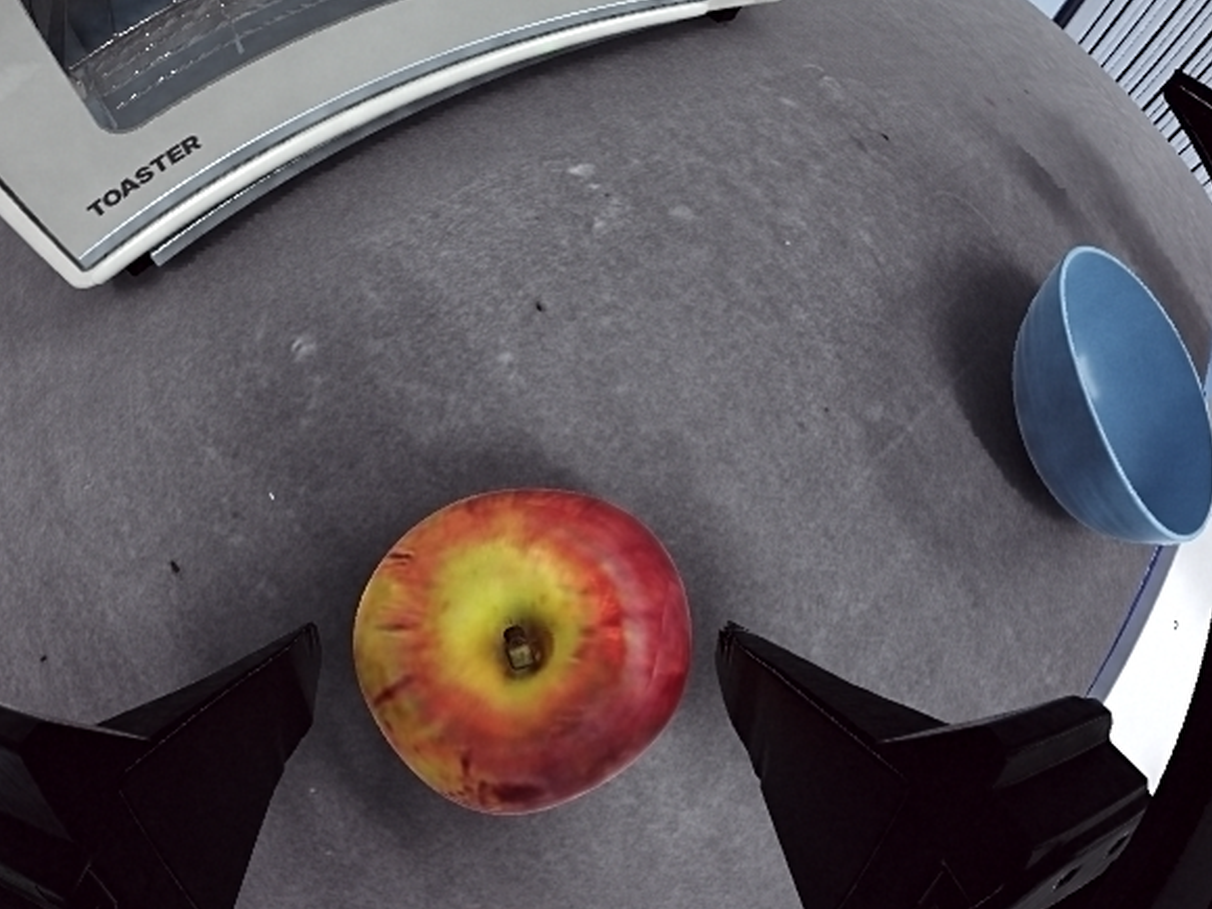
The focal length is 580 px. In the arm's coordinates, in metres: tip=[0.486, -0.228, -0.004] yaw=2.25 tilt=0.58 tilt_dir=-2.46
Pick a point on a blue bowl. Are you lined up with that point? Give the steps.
Blue bowl: at (1133, 391)
Spot straight below the gripper: (514, 648)
Offset right in the image: about 0.276 m
Offset up in the image: about 0.084 m
Image right, in the arm's axes = (cos(yaw), sin(yaw)) = (cos(2.25), sin(2.25)) = (-0.628, 0.778)
Image up, in the arm's axes = (-sin(yaw), cos(yaw)) = (-0.778, -0.628)
Move = offset right * image right + offset up * image up = 0.276 * (-0.628, 0.778) + 0.084 * (-0.778, -0.628) = (-0.239, 0.162) m
Goal = tip + move = (0.486, -0.228) + (-0.239, 0.162) = (0.247, -0.066) m
Length of the move = sqrt((-0.239)^2 + 0.162^2) = 0.289 m
Lined up (within 0.02 m)? 0.289 >= 0.02, so no
